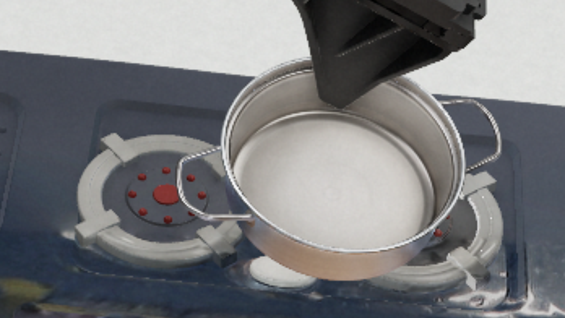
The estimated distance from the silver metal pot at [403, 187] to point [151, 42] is 4.2 ft.
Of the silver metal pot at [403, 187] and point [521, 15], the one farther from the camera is point [521, 15].
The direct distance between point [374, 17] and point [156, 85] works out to 0.6 ft.
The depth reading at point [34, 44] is 7.0 ft.
